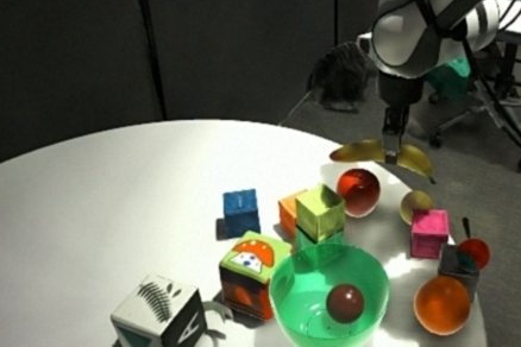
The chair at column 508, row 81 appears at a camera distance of 2.314 metres.
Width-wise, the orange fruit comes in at 0.072 metres.
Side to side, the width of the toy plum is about 0.051 metres.
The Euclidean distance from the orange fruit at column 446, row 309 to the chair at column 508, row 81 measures 1.854 metres.
